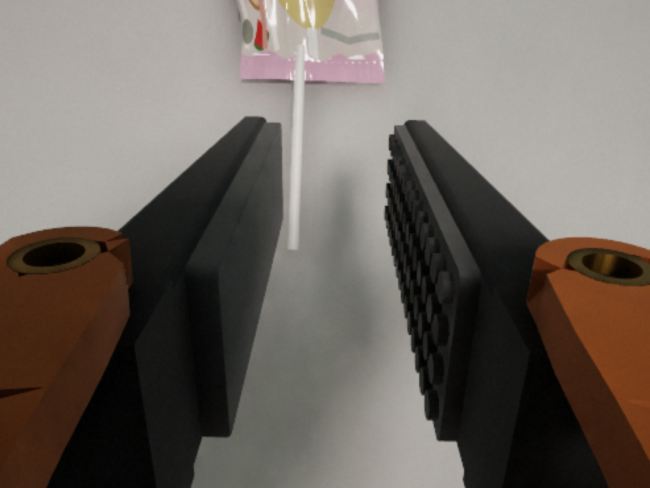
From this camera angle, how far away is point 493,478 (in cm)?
4.4

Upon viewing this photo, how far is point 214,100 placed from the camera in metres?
0.163

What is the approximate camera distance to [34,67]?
164 millimetres

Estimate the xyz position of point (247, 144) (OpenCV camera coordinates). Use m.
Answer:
(-0.012, -0.016, 0.087)

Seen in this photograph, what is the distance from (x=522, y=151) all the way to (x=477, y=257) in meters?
0.123

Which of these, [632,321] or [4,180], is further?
[4,180]

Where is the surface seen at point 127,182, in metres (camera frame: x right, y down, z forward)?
(-0.059, -0.018, 0.165)

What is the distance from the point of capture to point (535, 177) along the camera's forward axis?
0.163 meters

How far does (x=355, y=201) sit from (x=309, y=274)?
0.026 m

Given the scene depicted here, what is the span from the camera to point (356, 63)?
0.159 m

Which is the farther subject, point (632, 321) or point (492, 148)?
point (492, 148)

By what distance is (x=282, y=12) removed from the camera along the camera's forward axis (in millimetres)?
155

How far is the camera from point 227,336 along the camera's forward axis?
0.179ft

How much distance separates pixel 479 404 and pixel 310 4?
0.136 m

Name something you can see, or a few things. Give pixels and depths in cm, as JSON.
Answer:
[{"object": "pink flat wrapped lollipop", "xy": [313, 36], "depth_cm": 15.8}]

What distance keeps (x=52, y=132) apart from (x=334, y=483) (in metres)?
0.135

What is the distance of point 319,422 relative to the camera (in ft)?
0.550
